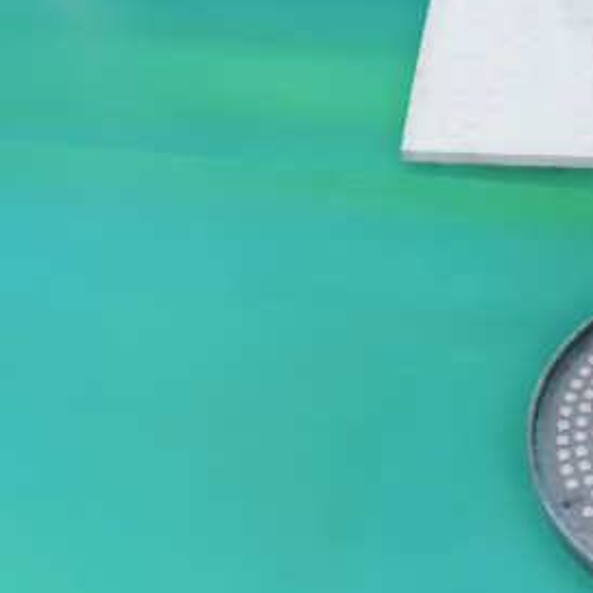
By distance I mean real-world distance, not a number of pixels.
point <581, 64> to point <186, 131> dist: 0.118m.
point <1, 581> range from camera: 0.382m.
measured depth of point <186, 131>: 0.489m.
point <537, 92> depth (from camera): 0.466m.
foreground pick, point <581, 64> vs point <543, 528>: Point <543, 528>.
